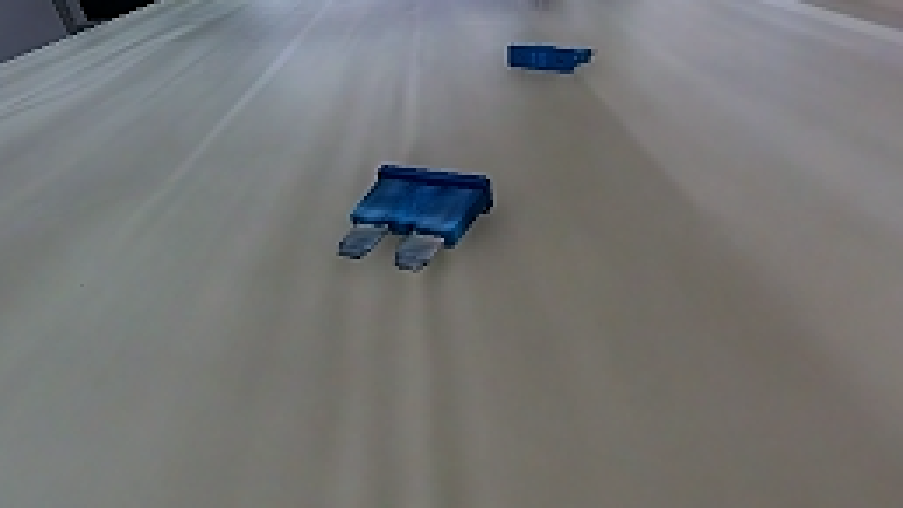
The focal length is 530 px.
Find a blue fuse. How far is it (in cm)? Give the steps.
Position in the image: (435, 218)
Opposite edges: (353, 212), (472, 227)
Span in pixels = √((472 − 353)² + (227 − 212)²) = 120 px
True span ≈ 1.8 cm
Distance = focal length × true span / span in pixels = 530 × 1.8 / 120 = 8.0 cm
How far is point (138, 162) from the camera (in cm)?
11.3
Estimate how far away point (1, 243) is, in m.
0.089
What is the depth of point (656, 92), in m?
0.114
